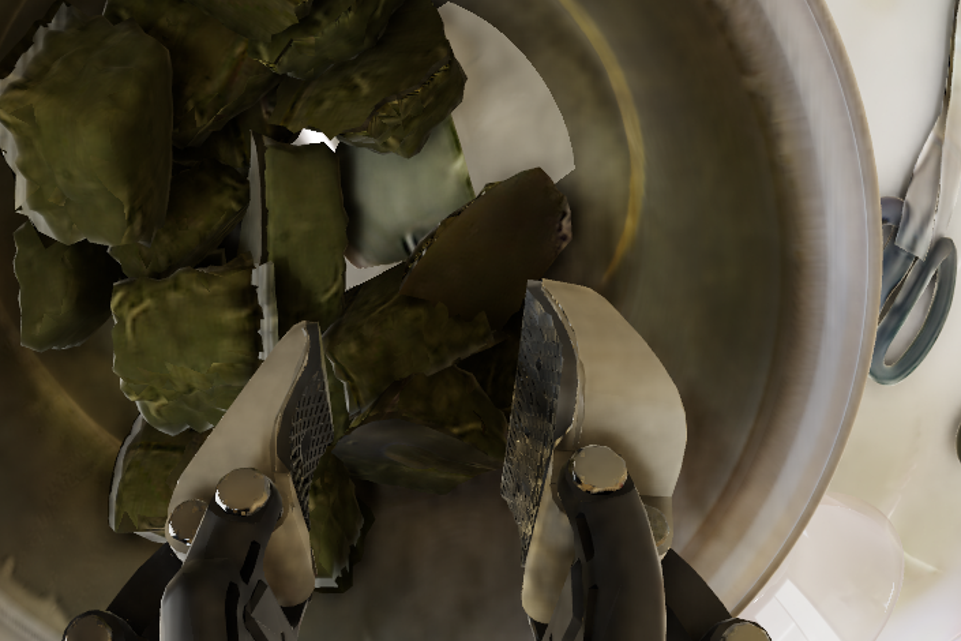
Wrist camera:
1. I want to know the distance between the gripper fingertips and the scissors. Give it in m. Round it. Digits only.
0.23
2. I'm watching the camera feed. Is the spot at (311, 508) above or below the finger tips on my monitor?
below
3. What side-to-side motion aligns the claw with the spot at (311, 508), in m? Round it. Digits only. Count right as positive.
-0.04
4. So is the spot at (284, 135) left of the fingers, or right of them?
left
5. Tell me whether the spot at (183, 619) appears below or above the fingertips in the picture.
below
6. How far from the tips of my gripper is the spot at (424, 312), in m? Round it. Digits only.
0.05
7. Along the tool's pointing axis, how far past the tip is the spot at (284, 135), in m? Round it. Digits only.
0.08
